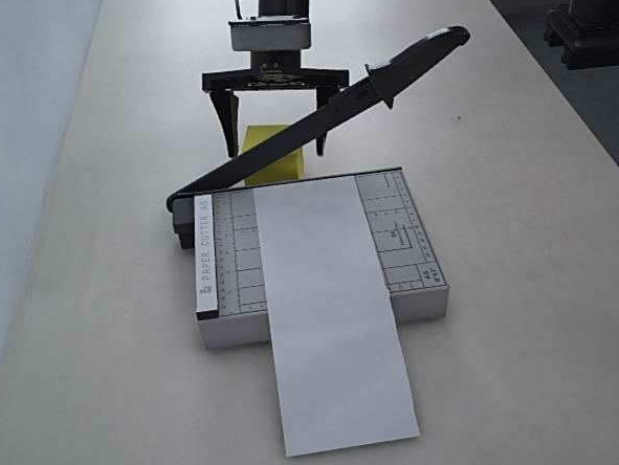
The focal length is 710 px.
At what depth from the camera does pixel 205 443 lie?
0.556 m

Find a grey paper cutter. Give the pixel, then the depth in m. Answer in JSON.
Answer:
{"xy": [211, 222], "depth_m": 0.685}

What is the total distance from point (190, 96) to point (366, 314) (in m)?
0.503

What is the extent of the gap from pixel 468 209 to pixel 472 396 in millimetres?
242

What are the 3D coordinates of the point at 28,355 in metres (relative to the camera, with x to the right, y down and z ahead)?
(-0.253, 0.111, 0.636)

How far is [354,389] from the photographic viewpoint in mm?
564

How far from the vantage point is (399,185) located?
0.728 m

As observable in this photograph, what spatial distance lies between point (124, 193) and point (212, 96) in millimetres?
155

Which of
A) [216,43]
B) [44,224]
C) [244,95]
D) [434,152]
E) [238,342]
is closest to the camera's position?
[238,342]

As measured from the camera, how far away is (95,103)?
97.6 centimetres

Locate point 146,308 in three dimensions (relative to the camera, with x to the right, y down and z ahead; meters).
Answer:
(-0.155, 0.072, 0.672)

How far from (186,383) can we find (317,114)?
287 mm

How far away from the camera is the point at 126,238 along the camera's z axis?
0.752 meters

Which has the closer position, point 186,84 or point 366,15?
point 186,84

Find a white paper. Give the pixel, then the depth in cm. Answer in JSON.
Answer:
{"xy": [296, 223], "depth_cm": 69.0}

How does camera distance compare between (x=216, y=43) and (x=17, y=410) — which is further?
(x=216, y=43)

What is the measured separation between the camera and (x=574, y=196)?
0.763m

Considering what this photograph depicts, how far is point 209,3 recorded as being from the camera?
121.5 cm

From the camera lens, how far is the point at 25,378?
24.25 inches
